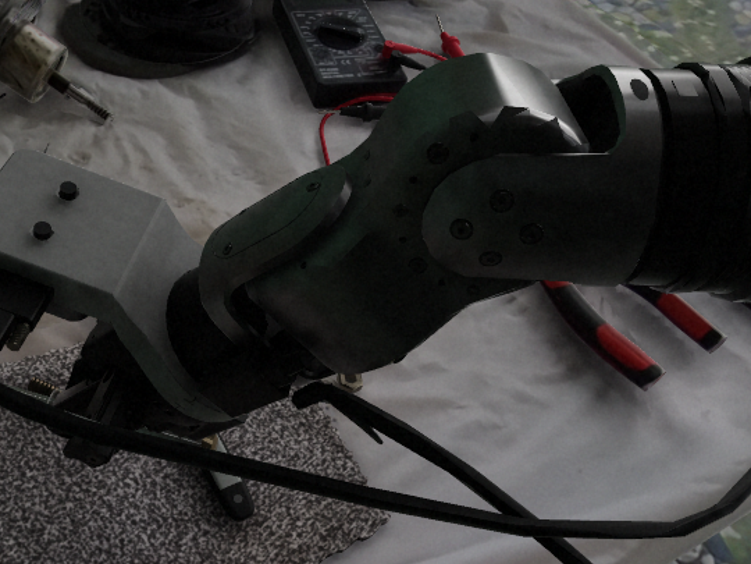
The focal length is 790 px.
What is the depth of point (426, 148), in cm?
19.5
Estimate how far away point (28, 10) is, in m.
0.546
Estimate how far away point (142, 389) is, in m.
0.279
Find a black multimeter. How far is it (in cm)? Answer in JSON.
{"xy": [355, 63], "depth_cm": 60.4}
